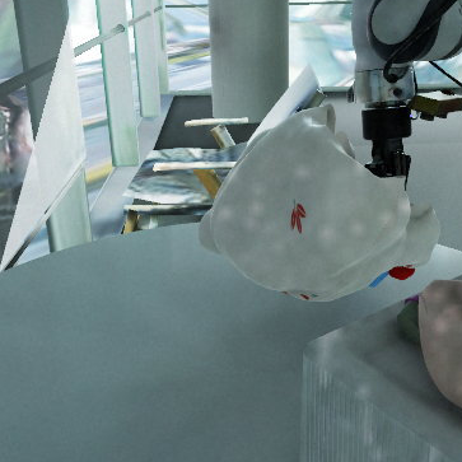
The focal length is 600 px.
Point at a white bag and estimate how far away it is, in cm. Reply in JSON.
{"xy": [297, 203], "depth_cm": 71.3}
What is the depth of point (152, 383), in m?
0.731
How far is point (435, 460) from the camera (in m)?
0.410
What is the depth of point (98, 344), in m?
0.812
